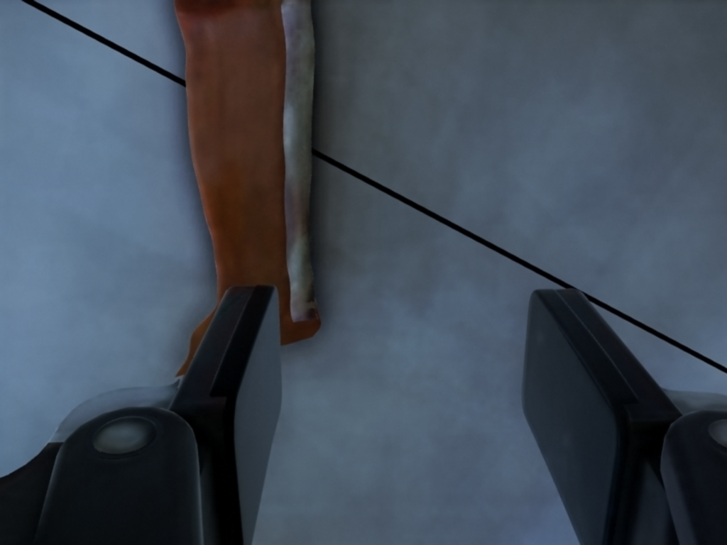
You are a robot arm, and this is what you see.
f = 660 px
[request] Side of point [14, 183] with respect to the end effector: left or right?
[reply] left
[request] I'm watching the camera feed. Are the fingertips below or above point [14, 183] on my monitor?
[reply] below
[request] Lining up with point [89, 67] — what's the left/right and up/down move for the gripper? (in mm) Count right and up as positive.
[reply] -65, +39
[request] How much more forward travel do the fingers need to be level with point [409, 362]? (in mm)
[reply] 52
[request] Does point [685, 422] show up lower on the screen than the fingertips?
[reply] yes
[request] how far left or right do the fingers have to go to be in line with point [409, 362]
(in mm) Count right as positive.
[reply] +5
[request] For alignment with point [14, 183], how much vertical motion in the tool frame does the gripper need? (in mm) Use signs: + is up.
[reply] +14
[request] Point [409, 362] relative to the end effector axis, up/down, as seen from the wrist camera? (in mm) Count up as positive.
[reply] -32
